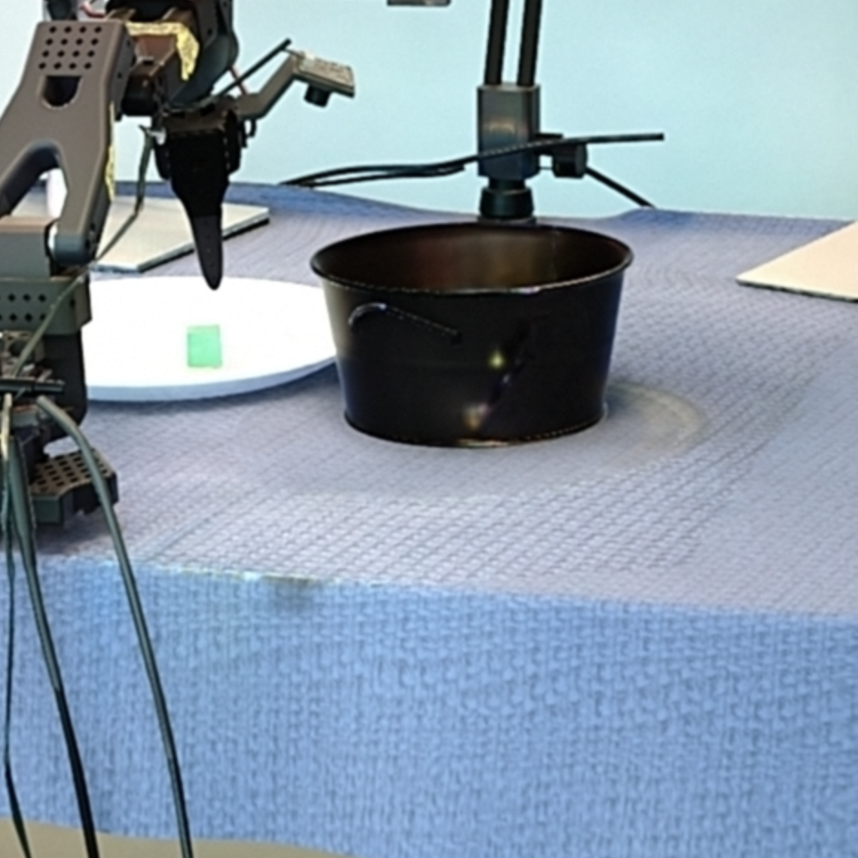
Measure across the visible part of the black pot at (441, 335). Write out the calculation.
Physical size ≈ 14.9 cm
Opposite edges: (330, 335), (615, 335)
Size in pixels = 615 - 330 = 285 px
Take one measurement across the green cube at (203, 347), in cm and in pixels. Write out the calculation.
Physical size ≈ 2.5 cm
Opposite edges: (203, 324), (203, 367)
Size in pixels = 367 - 324 = 43 px
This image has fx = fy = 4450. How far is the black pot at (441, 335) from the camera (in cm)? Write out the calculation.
Depth = focal length · physical size / size in pixels = 4450 · 14.9 / 285 = 232.6 cm
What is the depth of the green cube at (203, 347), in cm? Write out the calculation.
Depth = focal length · physical size / size in pixels = 4450 · 2.5 / 43 = 258.7 cm
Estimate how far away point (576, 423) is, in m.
2.321
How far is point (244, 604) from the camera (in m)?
2.099
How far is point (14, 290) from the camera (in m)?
2.190
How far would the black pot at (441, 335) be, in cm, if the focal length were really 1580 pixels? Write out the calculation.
Depth = focal length · physical size / size in pixels = 1580 · 14.9 / 285 = 82.6 cm
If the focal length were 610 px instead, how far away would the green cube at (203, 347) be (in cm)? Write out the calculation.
Depth = focal length · physical size / size in pixels = 610 · 2.5 / 43 = 35.5 cm
